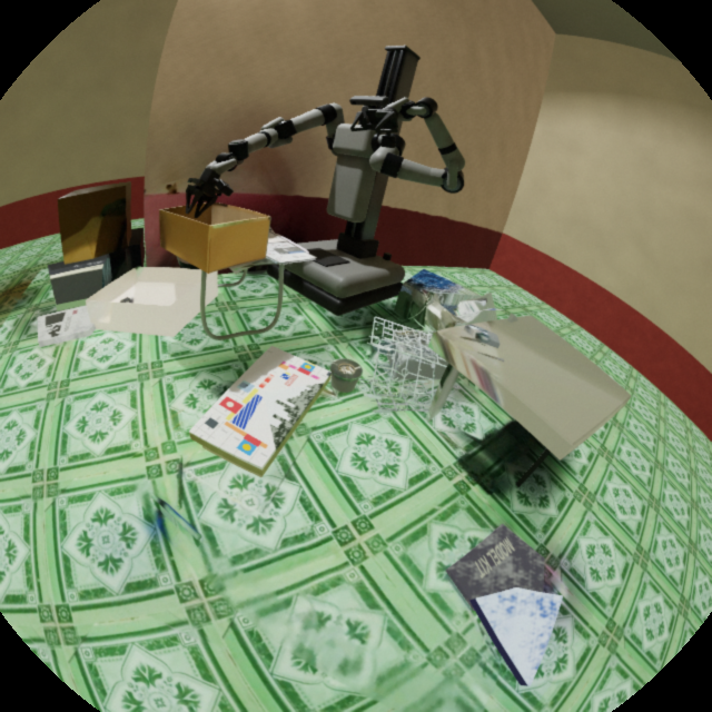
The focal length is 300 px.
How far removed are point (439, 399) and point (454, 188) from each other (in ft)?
2.351

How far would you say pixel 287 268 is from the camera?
1.256 meters

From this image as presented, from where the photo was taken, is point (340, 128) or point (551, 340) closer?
point (551, 340)

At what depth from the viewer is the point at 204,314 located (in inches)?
33.80

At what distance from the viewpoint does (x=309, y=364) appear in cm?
84.4

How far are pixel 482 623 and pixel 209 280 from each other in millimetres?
1358

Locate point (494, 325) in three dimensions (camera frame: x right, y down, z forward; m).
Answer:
(0.371, -0.082, 0.748)

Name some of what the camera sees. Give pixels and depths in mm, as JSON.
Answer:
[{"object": "grey-beige furniture", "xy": [542, 375], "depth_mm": 577}, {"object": "white box lid", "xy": [157, 288], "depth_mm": 1054}, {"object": "printed board game box", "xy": [289, 391], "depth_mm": 739}, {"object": "carton", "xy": [98, 209], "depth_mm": 843}, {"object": "open brown cardboard box", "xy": [221, 243], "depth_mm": 631}]

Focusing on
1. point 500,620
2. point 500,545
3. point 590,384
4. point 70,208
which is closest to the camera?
point 500,620

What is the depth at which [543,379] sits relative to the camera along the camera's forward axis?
562 millimetres

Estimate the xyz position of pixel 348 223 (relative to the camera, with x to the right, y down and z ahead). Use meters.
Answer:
(-0.033, -0.610, 1.296)

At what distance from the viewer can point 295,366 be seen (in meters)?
0.822

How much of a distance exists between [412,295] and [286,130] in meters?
0.884

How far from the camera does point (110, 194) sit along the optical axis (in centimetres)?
86.0

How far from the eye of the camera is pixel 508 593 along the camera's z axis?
413 millimetres

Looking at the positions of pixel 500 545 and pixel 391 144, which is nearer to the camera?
pixel 500 545

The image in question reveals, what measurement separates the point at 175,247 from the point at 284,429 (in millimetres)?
583

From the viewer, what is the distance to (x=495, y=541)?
1.781 feet
